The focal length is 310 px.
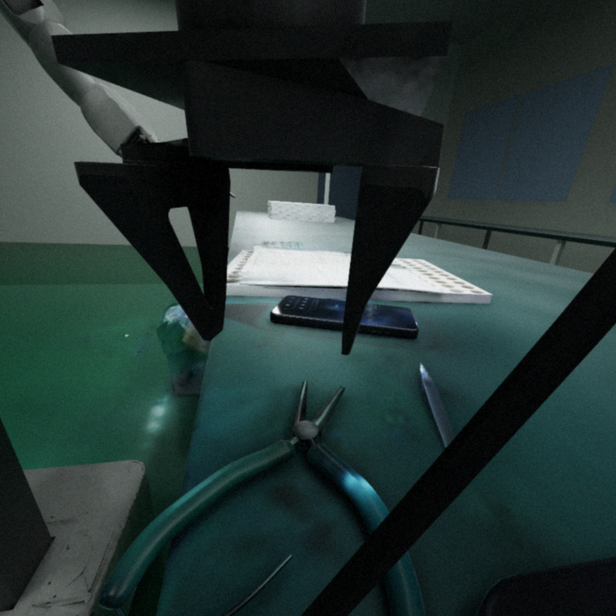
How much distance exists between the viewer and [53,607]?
496 mm

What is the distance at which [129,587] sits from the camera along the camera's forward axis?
0.322 feet

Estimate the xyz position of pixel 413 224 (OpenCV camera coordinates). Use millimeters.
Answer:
(31, -23, 88)

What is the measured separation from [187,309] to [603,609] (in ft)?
0.591

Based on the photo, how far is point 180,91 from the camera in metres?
0.115

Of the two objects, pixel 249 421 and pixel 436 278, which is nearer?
pixel 249 421

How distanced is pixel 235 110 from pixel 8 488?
2.384 feet

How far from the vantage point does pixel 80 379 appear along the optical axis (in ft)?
5.165

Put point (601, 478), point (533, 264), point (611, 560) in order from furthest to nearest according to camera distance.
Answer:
point (533, 264)
point (601, 478)
point (611, 560)

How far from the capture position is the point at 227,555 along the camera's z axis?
0.373ft

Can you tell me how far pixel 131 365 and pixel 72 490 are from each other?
43.66 inches

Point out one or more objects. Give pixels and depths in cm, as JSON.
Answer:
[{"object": "tweezers", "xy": [434, 401], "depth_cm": 20.8}, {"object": "black phone", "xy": [314, 311], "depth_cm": 35.2}, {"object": "green pliers", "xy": [181, 518], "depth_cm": 12.0}]

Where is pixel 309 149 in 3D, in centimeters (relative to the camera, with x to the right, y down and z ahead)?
(0.1, -4.1, 8.5)

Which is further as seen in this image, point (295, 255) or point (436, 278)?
point (295, 255)

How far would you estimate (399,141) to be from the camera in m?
0.080

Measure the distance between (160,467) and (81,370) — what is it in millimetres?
922

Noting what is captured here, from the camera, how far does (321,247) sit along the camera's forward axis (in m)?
0.948

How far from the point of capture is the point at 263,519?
12.8 centimetres
